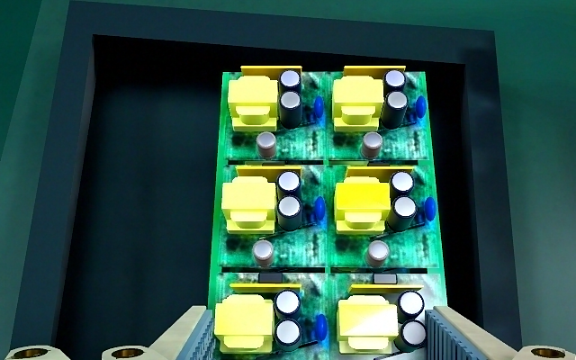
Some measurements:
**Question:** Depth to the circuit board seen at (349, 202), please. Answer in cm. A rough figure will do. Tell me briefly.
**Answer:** 18 centimeters or so.

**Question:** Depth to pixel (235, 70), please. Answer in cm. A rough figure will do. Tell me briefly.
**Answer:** 29 centimeters or so.

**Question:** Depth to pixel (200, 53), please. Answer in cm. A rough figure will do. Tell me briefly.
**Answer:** 28 centimeters or so.

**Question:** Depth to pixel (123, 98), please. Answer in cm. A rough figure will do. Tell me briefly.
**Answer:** 28 centimeters or so.

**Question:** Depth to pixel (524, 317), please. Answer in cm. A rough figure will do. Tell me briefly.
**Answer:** 25 centimeters or so.

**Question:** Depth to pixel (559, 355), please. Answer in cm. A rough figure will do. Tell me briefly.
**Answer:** 11 centimeters or so.

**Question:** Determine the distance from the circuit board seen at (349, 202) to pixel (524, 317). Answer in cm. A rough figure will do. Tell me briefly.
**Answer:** roughly 11 centimeters

